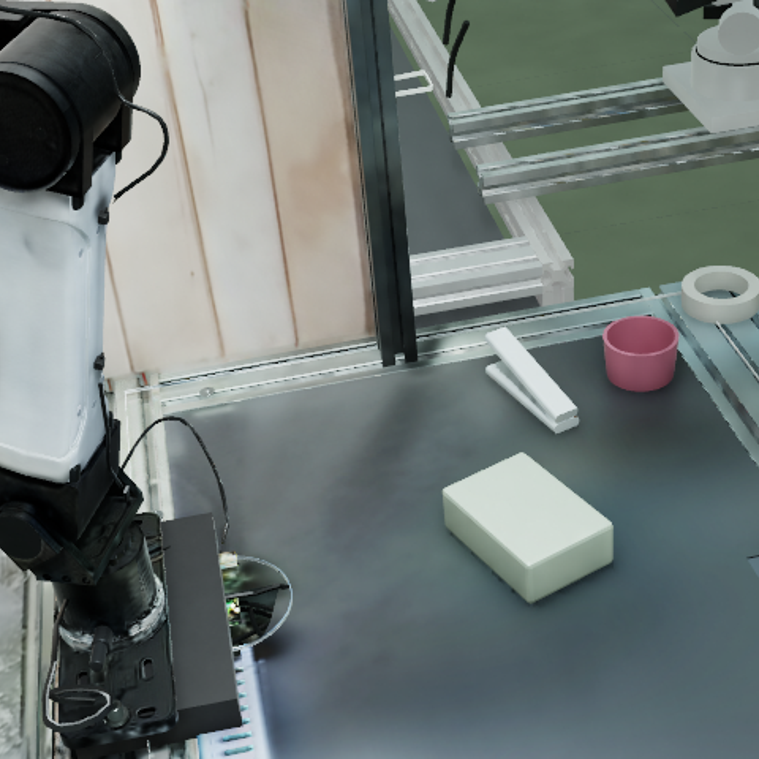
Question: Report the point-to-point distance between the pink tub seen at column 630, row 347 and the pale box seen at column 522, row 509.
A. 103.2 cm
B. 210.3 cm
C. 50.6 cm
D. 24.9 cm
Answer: D.

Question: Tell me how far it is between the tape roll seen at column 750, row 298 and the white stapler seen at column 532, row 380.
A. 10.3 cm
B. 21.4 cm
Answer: B.

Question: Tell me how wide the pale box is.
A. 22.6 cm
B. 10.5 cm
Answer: B.

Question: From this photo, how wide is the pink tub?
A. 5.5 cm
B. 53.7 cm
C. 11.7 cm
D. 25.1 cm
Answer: A.

